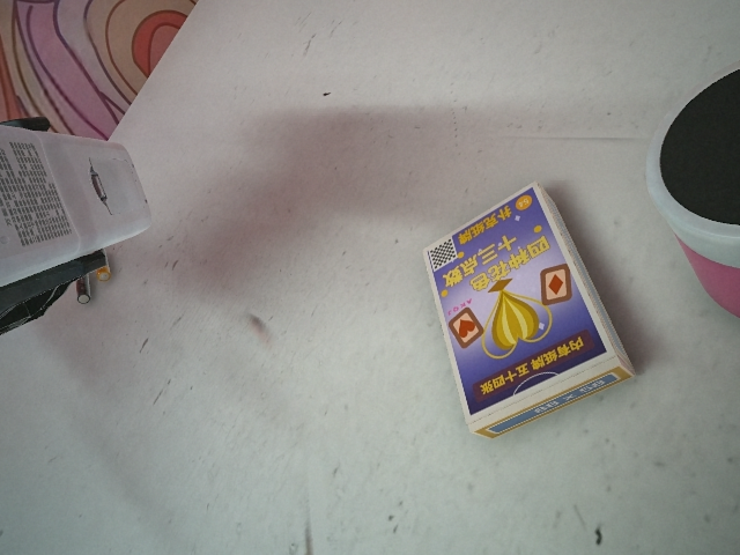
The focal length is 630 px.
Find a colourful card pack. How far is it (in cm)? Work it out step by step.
Location: (517, 300)
Edges: (446, 343), (589, 276)
Apparent span = sqrt((589 - 446)^2 + (343 - 276)^2) = 158 px
Real span ≈ 5.9 cm
Depth = focal length * real span / apparent span = 630 * 5.9 / 158 = 23.5 cm
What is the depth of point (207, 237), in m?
0.452
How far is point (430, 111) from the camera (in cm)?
35.7
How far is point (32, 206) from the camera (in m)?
0.199
